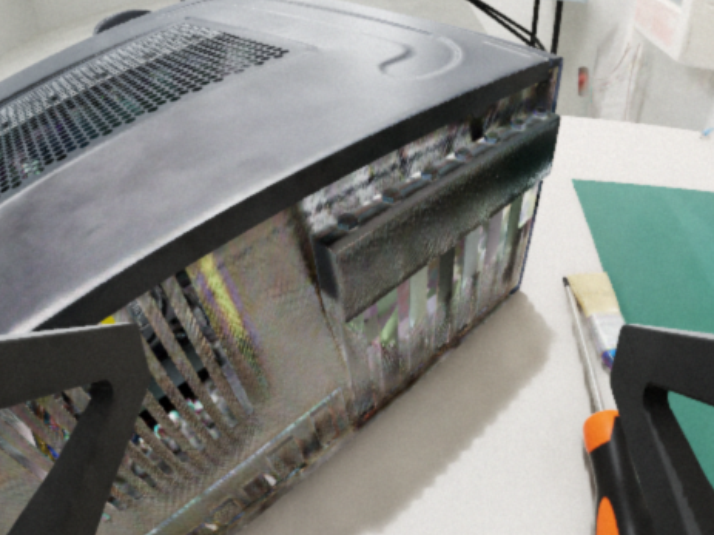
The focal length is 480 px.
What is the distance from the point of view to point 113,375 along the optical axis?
83 mm

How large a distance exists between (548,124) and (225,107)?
0.14 metres

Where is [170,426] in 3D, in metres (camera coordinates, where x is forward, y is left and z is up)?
(0.153, 0.067, -0.055)

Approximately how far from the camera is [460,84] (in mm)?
176

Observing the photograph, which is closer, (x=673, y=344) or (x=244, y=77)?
(x=673, y=344)

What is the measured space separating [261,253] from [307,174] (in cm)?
2.8

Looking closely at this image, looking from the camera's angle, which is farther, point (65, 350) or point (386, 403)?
point (386, 403)

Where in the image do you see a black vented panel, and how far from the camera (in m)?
[213, 161], 0.144 m

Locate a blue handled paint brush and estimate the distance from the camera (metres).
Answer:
(591, 293), 0.300 metres

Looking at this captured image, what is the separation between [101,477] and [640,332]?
0.342 feet

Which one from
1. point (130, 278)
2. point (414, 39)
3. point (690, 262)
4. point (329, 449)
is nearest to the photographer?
point (130, 278)

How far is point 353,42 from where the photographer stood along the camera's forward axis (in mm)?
218

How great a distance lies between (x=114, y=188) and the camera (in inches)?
5.47

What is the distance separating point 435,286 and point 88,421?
7.23 inches

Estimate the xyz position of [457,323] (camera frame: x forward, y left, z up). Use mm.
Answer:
(278, -60, -33)

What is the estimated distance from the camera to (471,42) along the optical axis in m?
0.21

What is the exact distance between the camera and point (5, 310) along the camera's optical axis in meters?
0.10

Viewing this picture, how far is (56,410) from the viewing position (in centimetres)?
11.6

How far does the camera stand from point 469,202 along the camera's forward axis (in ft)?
0.62
